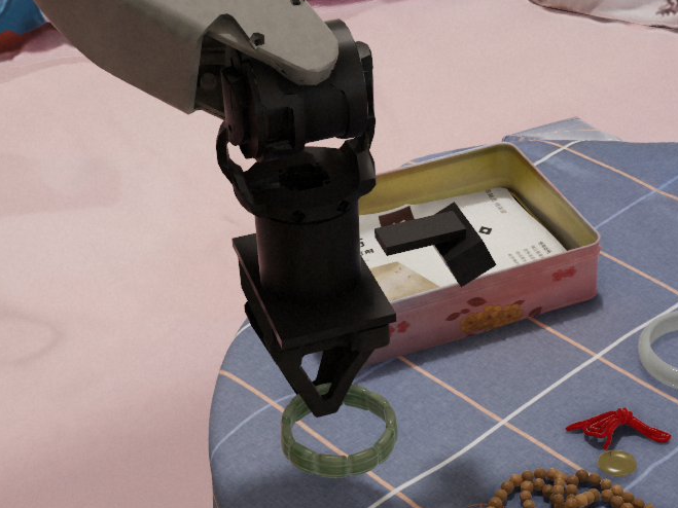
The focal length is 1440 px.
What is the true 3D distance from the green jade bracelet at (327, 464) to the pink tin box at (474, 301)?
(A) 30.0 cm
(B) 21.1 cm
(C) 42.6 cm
(B) 21.1 cm
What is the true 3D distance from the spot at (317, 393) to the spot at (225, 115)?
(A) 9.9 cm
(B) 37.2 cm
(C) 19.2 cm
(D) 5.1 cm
(C) 19.2 cm
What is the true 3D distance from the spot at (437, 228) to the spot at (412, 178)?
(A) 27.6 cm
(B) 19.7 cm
(A) 27.6 cm
